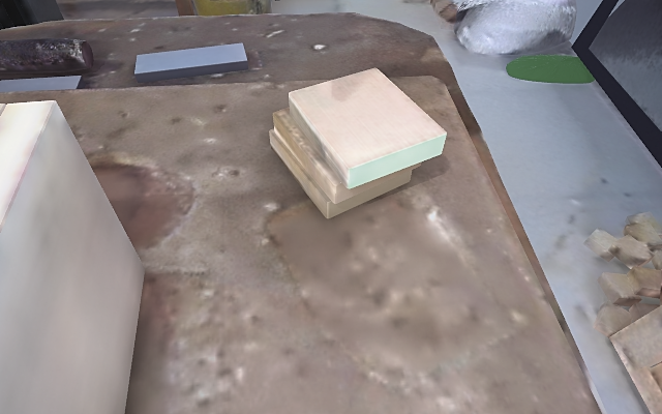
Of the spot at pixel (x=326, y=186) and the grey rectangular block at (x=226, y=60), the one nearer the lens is the spot at pixel (x=326, y=186).
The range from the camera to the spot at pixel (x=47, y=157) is 0.17 m.
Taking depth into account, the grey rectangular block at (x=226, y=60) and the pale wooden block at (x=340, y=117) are 0.22 m apart.
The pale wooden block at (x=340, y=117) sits 0.28 m from the camera.
